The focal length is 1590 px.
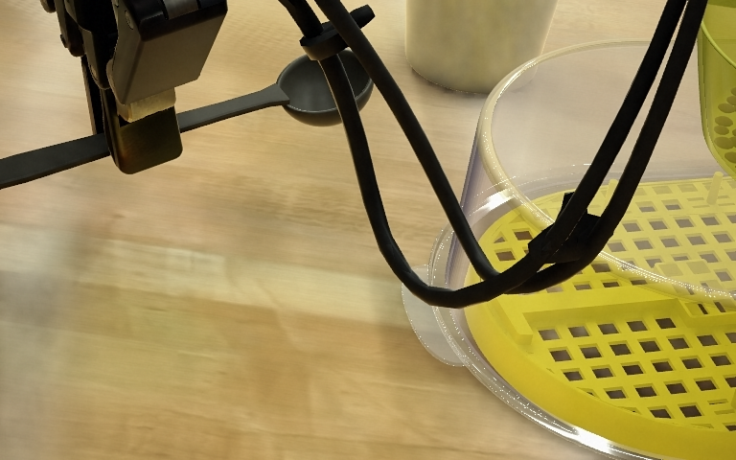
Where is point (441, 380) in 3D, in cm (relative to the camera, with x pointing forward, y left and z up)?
(53.0, -2.4, -5.0)

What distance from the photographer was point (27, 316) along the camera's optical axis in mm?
534

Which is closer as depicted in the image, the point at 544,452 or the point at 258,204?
the point at 544,452

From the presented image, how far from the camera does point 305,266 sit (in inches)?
22.54

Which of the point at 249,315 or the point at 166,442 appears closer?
the point at 166,442

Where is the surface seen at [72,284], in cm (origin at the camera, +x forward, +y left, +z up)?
(55.1, 10.2, -1.9)

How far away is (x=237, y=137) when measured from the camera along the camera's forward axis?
2.087ft

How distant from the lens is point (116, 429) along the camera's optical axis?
0.50 meters

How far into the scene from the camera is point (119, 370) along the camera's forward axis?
518 millimetres

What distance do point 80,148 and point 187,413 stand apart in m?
0.10

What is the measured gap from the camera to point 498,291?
383mm

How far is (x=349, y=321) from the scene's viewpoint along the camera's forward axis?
1.806 ft

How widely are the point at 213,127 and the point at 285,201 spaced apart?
0.184ft

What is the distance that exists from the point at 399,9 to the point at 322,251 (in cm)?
19.4

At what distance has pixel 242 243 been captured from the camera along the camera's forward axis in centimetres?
58.0

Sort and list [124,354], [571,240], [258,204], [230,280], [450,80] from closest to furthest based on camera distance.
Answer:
[571,240], [124,354], [230,280], [258,204], [450,80]

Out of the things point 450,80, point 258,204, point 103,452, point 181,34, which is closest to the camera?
point 181,34

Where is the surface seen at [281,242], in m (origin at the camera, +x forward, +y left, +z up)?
(0.583, 0.032, -0.005)

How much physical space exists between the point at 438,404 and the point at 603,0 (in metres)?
0.31

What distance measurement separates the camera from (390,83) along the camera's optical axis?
39.5 centimetres

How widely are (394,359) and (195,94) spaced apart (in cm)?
17.7

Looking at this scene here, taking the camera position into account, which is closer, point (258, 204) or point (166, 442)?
point (166, 442)

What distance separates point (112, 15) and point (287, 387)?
0.433ft
